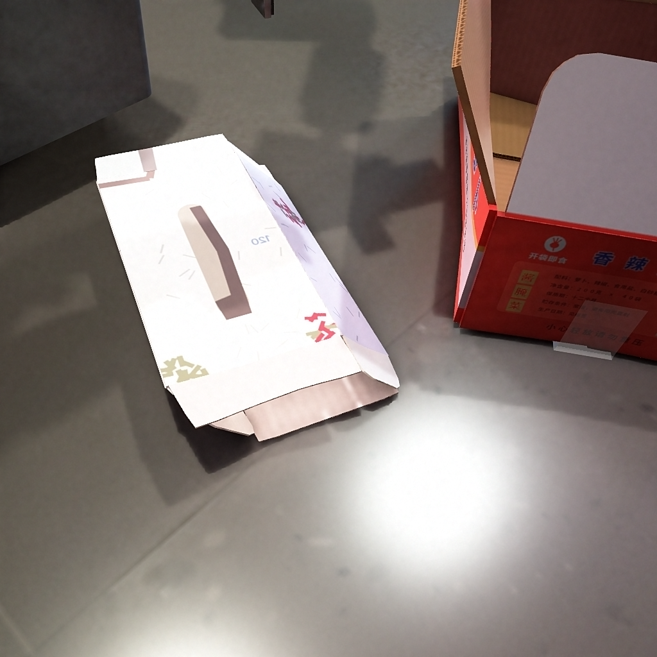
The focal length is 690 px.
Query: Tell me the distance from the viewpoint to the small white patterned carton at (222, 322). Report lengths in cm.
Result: Roughly 45.8 centimetres
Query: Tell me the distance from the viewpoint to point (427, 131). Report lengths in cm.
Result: Roughly 68.8 centimetres
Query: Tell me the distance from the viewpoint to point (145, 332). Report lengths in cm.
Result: Roughly 50.9 centimetres
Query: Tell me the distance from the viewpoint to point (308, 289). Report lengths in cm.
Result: Roughly 48.3 centimetres
